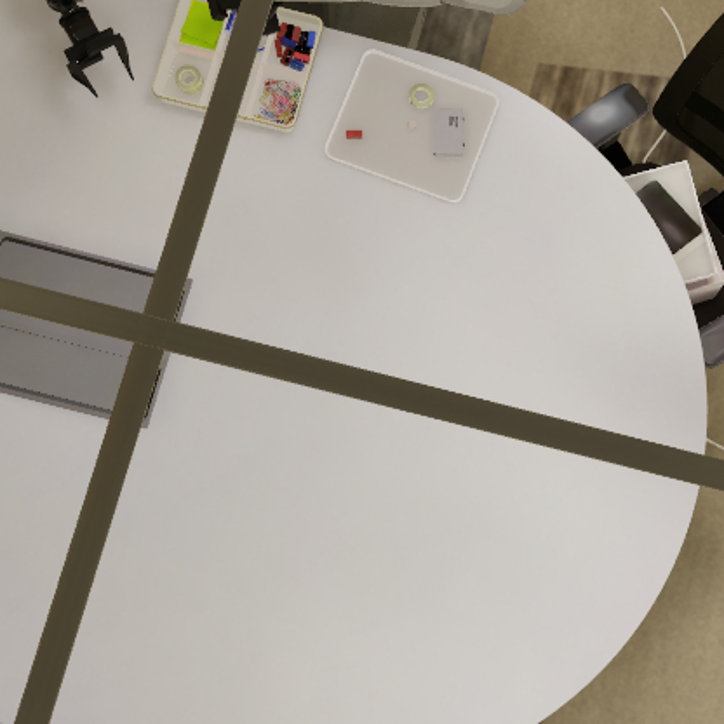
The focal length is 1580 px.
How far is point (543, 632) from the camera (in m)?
3.027
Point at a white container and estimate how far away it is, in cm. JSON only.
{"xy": [698, 261], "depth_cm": 341.4}
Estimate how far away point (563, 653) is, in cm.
302.1
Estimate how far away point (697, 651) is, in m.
3.752
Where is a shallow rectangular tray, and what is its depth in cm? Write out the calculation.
Pixel: (388, 133)
Edges: (344, 101), (481, 151)
Span in the image = √((481 − 344)² + (151 − 101)²) = 146 px
Real span ≈ 30.1 cm
Distance = focal length × real span ÷ span in the image = 1580 × 30.1 ÷ 146 = 325.7 cm
